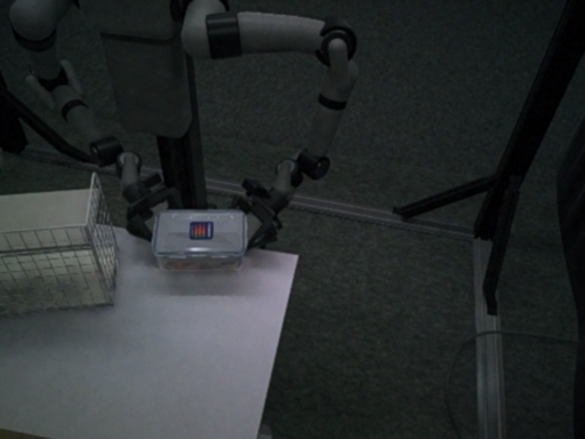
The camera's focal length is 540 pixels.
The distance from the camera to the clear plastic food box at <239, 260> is 1.16 metres.
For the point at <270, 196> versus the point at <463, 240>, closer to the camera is the point at <270, 196>.
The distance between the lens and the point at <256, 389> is 1.03 metres.
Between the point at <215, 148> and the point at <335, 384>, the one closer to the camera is the point at <335, 384>.
